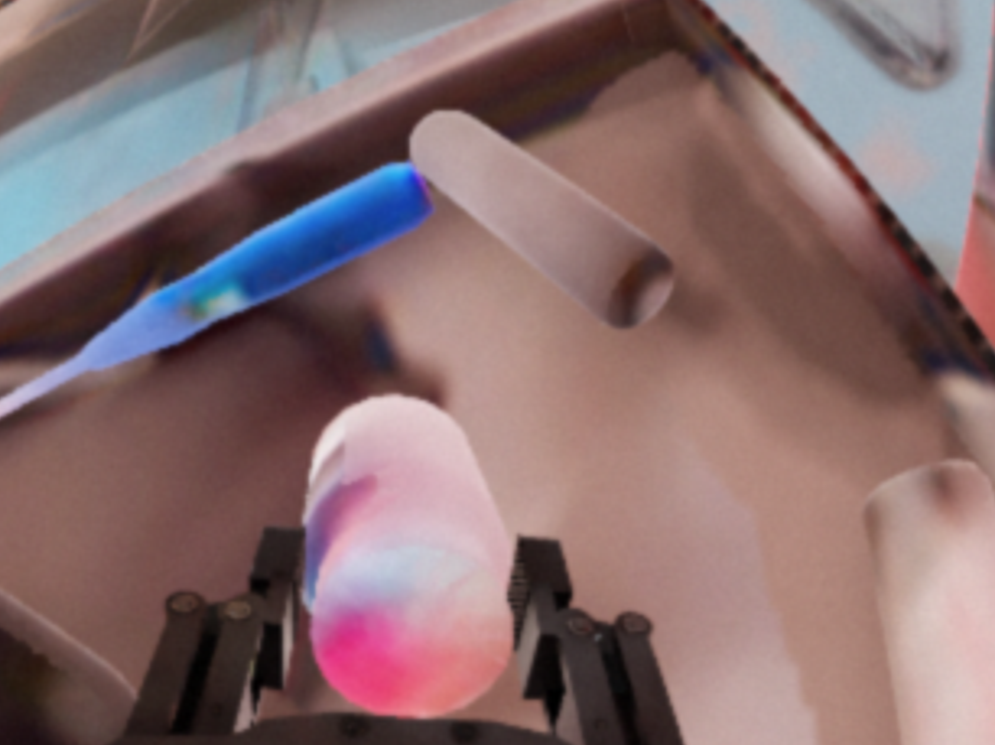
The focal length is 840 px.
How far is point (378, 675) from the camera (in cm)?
15.4
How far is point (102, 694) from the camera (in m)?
0.19
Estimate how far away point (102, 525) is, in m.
0.35
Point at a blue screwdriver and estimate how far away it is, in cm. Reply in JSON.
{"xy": [382, 193], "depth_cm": 34.8}
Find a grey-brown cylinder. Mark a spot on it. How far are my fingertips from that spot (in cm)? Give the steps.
Where the fingertips would meet: at (409, 558), depth ~ 17.1 cm
Grey-brown cylinder: at (564, 229), depth ~ 28.9 cm
Ahead = object depth - fingertip depth = 28.9 - 17.1 = 11.8 cm
Right of the fingertips ~ 5.6 cm
Down from the fingertips ~ -8.3 cm
Straight-line distance = sqrt(ahead**2 + right**2 + down**2) = sqrt(11.8**2 + 5.6**2 + (-8.3)**2) = 15.5 cm
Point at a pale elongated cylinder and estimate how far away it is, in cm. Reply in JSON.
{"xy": [960, 736], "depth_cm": 14.7}
